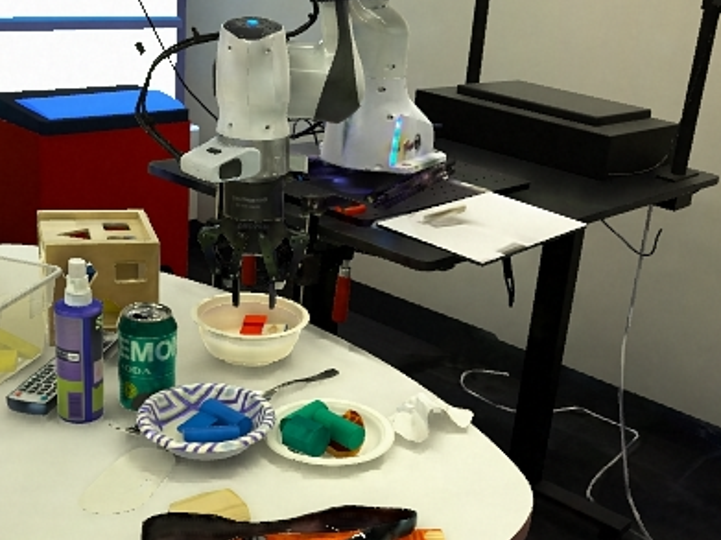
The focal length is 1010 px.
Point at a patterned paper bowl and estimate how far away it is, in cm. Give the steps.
Position in the image: (153, 421)
Edge pixels: (136, 422), (274, 422)
Size in the image = 274 - 136 = 138 px
Actual size: about 14.7 cm
Depth = focal length * actual size / size in the image = 1010 * 14.7 / 138 = 107.6 cm
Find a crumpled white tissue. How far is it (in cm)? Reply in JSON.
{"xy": [413, 415], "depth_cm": 122.8}
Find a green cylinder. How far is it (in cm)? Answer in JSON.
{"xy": [351, 437], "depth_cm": 113.3}
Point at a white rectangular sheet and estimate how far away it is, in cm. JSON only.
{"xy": [498, 216], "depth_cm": 159.5}
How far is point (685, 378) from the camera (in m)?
2.846
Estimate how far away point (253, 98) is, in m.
1.176
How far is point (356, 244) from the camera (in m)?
1.432
